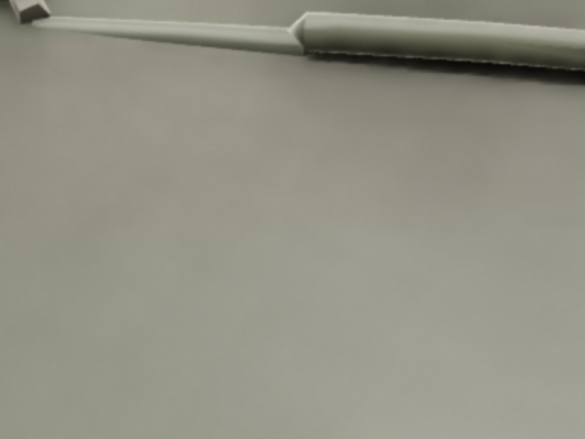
From this vantage point, how far off is the point at (149, 37)?
=> Depth: 405 mm.
Please tell me the depth of the point at (260, 240) as seen from the camera.
=> I'd say 370 mm.
Estimate the distance between the camera and the point at (512, 339).
=> Close to 356 mm.
Estimate, in the real 3D scene, the distance from the point at (170, 189) to the point at (339, 301).
=> Close to 30 mm.
Let me know the depth of the point at (391, 403).
=> The camera is 346 mm from the point at (391, 403).
